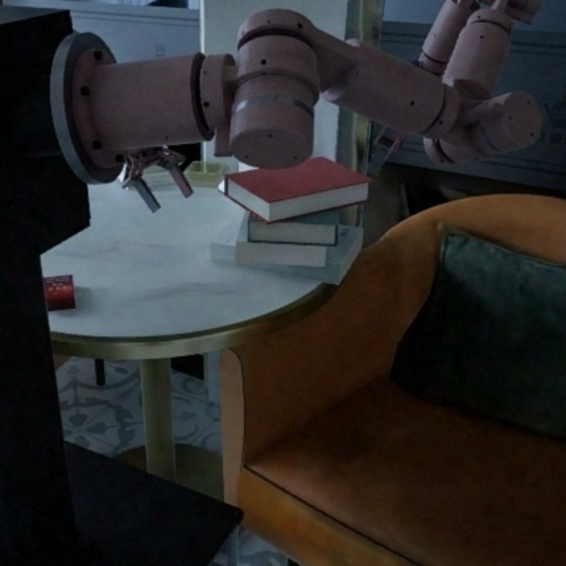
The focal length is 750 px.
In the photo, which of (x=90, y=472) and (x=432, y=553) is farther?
(x=90, y=472)

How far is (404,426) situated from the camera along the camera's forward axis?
1.48m

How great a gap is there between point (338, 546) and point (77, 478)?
1.704 feet

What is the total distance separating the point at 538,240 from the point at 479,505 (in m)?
0.55

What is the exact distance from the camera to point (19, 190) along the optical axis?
84.5 centimetres

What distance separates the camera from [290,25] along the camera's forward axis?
2.483 ft

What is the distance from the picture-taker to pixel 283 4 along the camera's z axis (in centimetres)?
160.9

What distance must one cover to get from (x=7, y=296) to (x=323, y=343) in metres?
0.67

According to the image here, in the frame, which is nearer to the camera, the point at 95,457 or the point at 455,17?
the point at 455,17

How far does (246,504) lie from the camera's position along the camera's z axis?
4.633 ft

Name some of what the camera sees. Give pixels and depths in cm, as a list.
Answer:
- armchair (432,552): 121.7 cm
- plain white book (252,250): 130.0 cm
- red book (310,182): 132.1 cm
- dark green cushion (541,322): 149.0 cm
- dark teal book (308,231): 128.0 cm

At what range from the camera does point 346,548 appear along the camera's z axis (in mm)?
1283

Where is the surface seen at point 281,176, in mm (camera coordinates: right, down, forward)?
(-4, -191, 1349)

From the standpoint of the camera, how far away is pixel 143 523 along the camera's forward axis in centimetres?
134.5

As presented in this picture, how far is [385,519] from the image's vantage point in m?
1.27

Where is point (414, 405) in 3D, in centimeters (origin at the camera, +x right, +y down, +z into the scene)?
(25.9, 24.5, 153.8)

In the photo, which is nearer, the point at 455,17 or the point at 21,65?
the point at 21,65

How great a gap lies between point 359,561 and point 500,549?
0.22 meters
